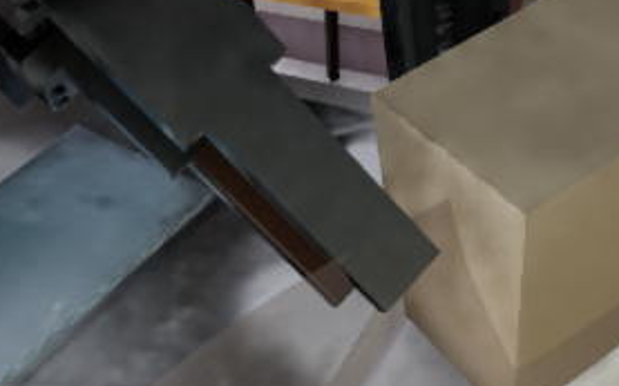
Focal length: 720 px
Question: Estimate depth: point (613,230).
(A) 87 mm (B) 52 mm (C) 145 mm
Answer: (C)

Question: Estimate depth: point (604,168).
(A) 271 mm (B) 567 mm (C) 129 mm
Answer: (C)

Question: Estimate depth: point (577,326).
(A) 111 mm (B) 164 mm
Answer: (B)

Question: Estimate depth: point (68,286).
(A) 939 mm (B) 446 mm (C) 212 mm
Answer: (C)

